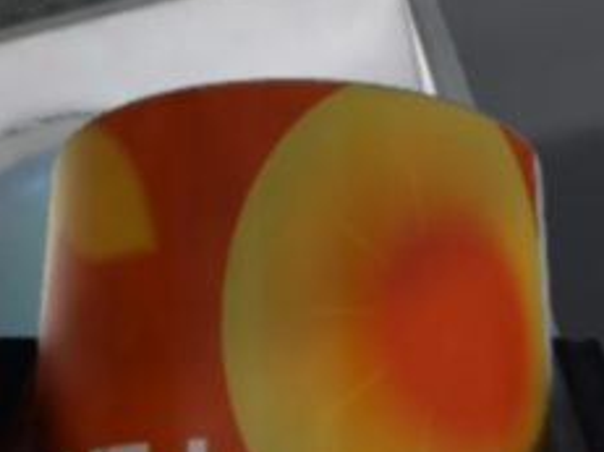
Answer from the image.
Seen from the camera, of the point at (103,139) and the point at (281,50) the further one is the point at (281,50).
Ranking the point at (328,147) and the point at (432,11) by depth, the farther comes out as the point at (432,11).
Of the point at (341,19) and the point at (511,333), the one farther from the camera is the point at (341,19).
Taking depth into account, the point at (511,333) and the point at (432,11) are 25.1 centimetres apart.
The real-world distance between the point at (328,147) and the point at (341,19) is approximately 28.0 centimetres.
